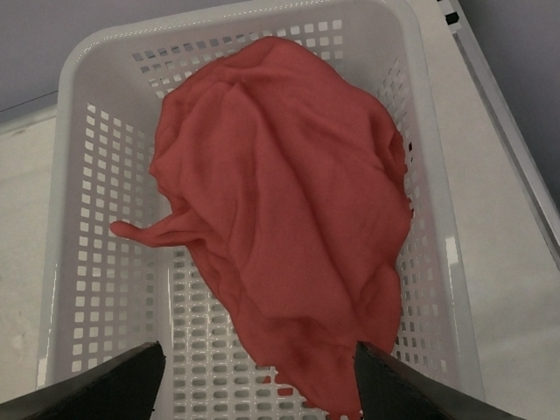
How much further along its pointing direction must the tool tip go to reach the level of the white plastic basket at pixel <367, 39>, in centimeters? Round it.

Around 25 cm.

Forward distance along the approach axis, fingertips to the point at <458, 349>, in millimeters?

Around 57 mm.

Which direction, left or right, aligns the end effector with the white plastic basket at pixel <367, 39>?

Right.

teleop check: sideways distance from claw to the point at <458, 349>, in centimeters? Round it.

Right 10 cm.

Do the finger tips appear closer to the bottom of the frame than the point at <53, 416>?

No.

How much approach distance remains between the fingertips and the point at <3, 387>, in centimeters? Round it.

Around 13 cm.

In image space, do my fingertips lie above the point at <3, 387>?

Yes.

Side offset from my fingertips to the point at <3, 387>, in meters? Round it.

Left 0.24 m.

